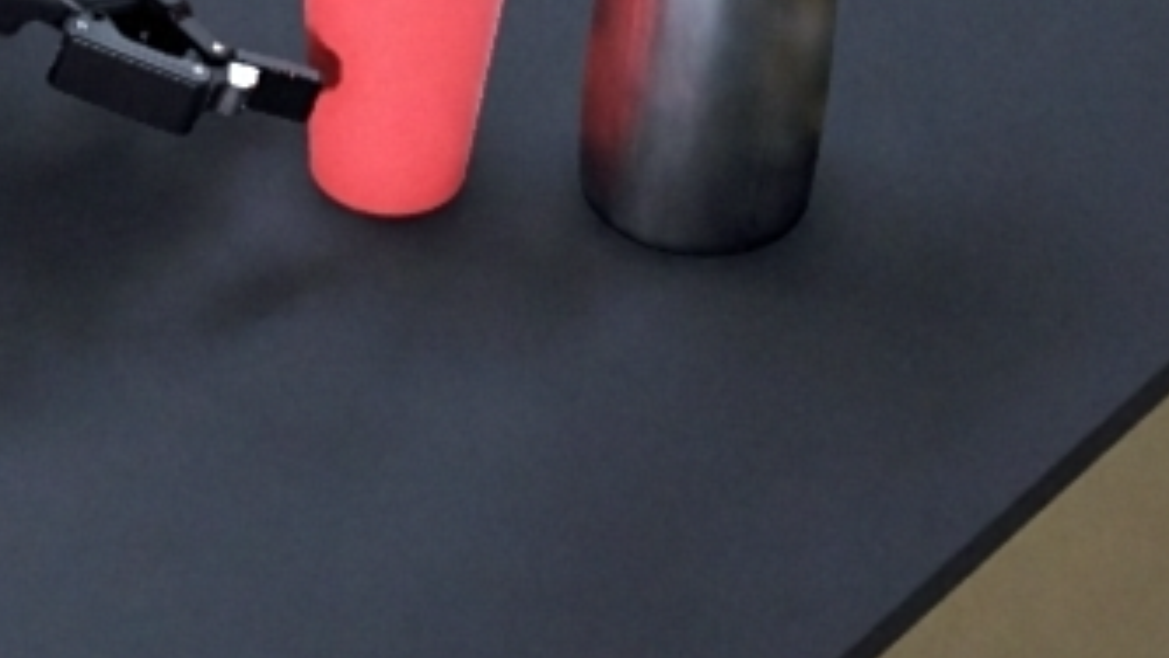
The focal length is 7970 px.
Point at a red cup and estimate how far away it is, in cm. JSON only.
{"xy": [414, 75], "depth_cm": 303.9}
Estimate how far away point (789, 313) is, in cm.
305.4
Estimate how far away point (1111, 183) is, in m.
3.133
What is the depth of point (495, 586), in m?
2.913
